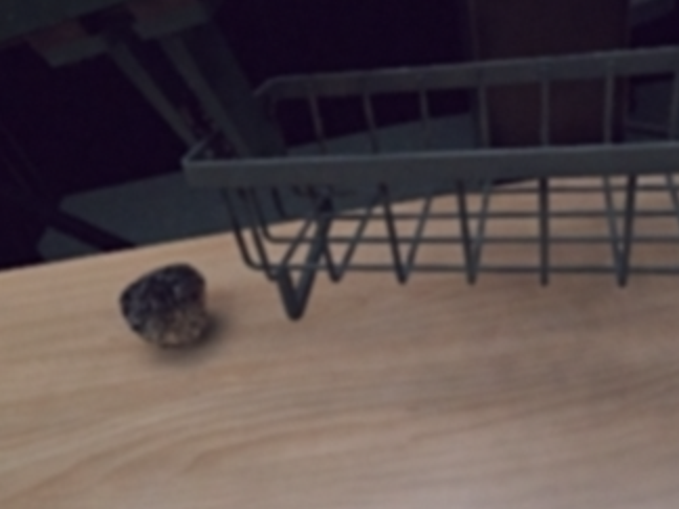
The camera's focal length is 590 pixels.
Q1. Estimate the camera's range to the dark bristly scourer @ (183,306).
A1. Depth: 0.431 meters.

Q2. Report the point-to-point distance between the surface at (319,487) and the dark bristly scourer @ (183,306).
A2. The distance is about 0.167 meters.

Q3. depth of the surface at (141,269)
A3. Close to 0.565 meters.

